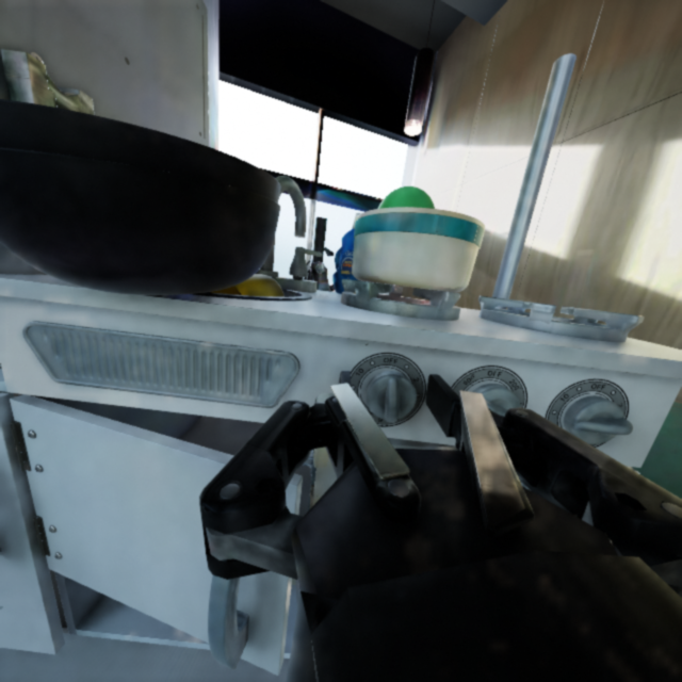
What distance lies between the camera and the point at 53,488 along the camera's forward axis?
20.3 centimetres

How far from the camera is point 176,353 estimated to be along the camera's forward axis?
0.176m

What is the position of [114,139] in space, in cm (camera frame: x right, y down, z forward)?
(-9.2, -8.2, 10.0)

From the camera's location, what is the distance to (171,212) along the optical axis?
119mm

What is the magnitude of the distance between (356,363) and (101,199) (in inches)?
6.08

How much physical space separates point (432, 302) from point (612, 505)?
0.182 m

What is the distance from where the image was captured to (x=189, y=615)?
199 millimetres

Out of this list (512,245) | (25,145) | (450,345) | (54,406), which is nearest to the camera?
(25,145)

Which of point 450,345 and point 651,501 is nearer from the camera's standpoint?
point 651,501

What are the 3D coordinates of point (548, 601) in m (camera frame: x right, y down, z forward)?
(0.024, 0.031, 0.029)

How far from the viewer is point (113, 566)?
0.682ft

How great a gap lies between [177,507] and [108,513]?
0.073 metres

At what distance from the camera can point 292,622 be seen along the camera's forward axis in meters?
0.293

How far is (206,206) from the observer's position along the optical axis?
126 millimetres

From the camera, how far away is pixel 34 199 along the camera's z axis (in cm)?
10.2

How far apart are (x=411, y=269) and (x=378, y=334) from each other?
0.074 meters

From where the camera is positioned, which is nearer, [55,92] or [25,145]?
[25,145]
